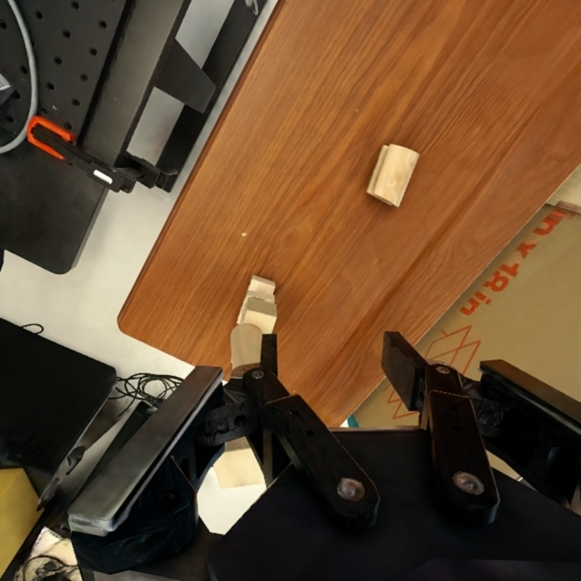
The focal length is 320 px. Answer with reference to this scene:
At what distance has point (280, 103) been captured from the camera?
304 mm

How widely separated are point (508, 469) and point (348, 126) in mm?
370

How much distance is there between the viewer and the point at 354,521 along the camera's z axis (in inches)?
2.44

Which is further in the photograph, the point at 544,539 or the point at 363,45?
the point at 363,45

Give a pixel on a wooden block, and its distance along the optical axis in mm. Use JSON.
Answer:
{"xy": [390, 172], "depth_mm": 304}

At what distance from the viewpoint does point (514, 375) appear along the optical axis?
4.37 inches

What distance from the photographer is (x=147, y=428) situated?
0.084m

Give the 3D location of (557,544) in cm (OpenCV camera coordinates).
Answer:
(5.3, 5.0, 6.3)

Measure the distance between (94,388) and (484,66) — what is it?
4.471 feet

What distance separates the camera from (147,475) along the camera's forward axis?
7.1cm

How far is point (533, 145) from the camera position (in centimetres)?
33.0

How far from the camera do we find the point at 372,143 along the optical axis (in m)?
0.322

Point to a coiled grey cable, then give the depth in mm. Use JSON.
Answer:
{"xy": [34, 97], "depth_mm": 314}

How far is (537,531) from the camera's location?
65mm

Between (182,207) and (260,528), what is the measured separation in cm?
32.2

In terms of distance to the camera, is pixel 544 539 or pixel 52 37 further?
pixel 52 37

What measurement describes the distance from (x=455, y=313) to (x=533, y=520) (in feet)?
1.266

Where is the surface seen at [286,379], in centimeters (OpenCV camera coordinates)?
(-0.6, 12.2, 43.2)

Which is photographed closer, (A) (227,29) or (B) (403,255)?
(B) (403,255)
